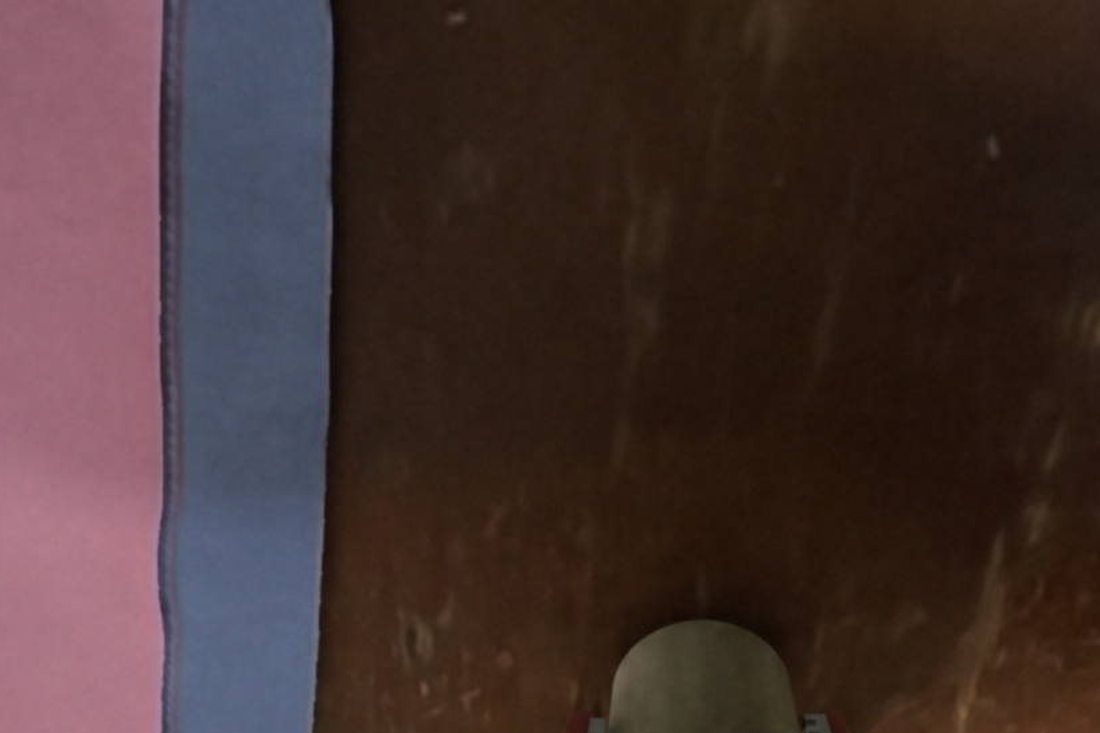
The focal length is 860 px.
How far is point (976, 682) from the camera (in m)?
0.193
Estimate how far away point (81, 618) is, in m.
0.183
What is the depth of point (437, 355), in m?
0.164
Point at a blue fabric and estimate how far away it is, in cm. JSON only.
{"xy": [256, 15], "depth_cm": 14.1}
